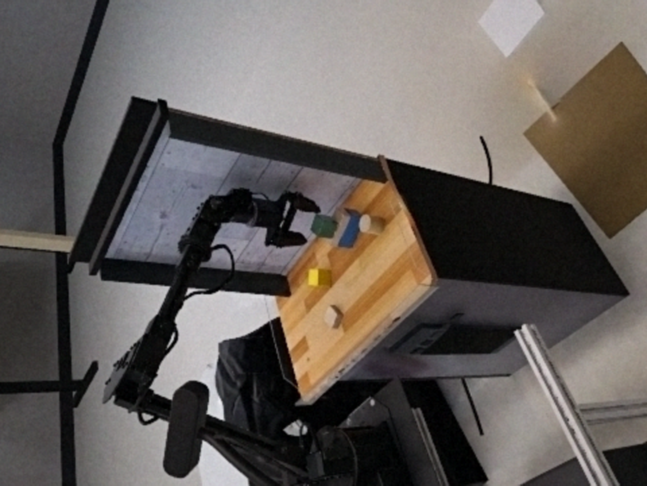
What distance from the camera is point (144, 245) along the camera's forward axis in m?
0.996

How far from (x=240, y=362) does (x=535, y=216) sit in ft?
2.214

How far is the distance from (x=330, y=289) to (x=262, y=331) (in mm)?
370

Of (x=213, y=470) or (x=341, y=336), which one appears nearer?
(x=341, y=336)

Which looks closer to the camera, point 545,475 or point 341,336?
point 545,475

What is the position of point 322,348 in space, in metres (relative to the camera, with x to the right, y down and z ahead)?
(-0.001, 0.189, 1.057)

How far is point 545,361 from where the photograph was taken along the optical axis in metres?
0.688

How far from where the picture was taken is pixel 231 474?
4.507ft

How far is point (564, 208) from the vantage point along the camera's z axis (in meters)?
1.244

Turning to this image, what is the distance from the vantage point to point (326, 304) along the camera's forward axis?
106.1 centimetres

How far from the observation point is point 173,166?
86.8 cm

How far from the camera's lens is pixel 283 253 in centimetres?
112.7

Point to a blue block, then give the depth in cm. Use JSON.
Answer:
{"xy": [351, 231], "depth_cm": 99.3}

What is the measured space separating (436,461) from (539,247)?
455mm

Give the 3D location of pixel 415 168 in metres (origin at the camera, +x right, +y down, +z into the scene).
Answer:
(0.160, -0.130, 1.020)

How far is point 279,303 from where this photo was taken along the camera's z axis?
1.201 meters

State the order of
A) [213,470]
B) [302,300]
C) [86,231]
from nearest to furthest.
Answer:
[86,231] → [302,300] → [213,470]

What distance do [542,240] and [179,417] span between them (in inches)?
31.04
